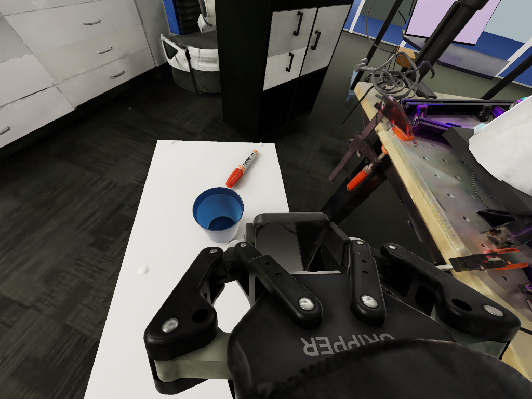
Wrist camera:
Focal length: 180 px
The blue cup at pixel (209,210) closer than 10 centimeters to the fingertips? Reply YES or NO.
Answer: NO
